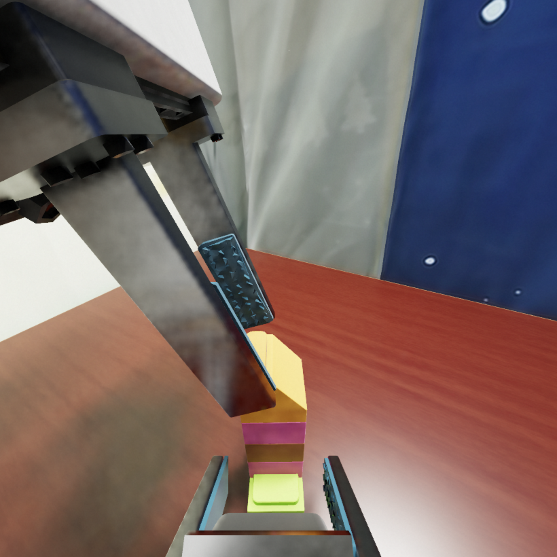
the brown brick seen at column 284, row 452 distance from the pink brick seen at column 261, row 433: 0.022 m.
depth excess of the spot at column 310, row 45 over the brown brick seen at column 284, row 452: 0.243 m.
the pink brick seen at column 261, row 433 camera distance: 0.125 m.
